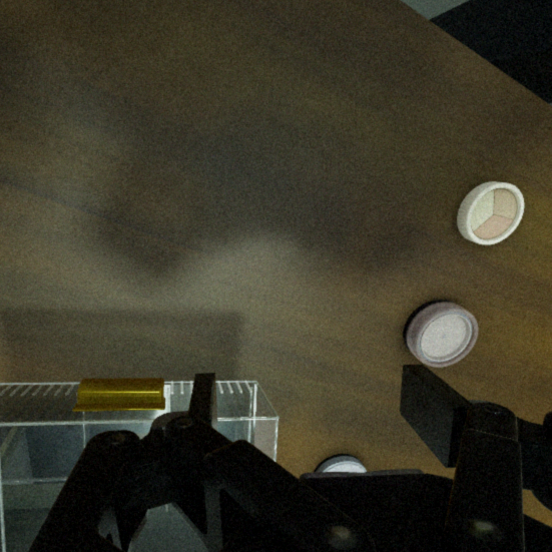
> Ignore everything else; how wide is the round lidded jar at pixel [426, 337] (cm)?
Around 5.7 centimeters, I'd say.
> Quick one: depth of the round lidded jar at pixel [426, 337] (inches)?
13.8 inches or so.
